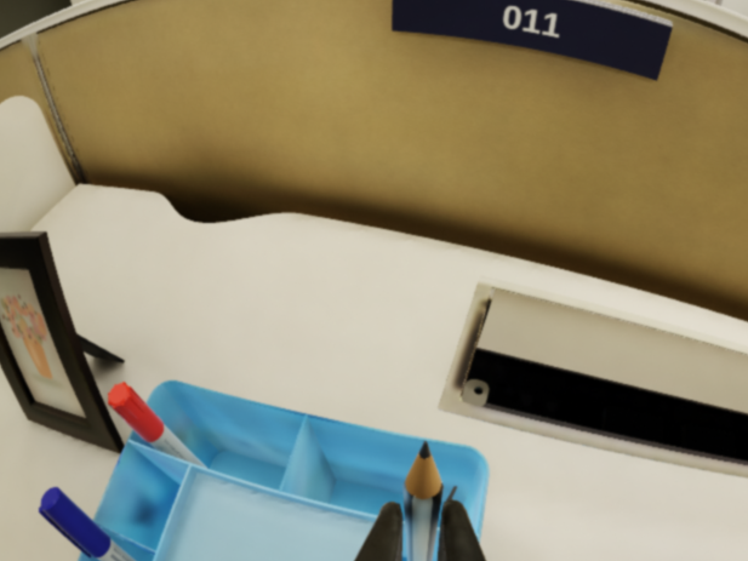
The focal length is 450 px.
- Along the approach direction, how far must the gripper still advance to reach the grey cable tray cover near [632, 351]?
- 239 millimetres
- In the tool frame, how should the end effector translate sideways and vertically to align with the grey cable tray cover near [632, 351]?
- Right 161 millimetres / down 99 millimetres
